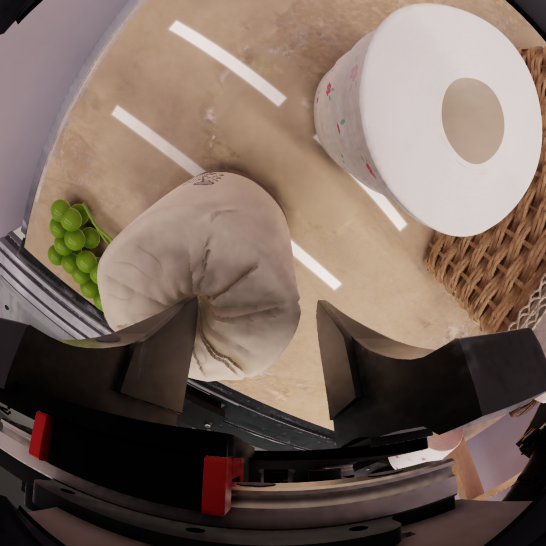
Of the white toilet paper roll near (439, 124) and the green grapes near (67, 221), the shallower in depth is the white toilet paper roll.
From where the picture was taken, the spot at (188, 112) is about 18 centimetres away.
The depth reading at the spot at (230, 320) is 13 centimetres.
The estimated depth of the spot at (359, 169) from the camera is 12 centimetres.
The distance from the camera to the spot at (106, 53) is 14 centimetres.
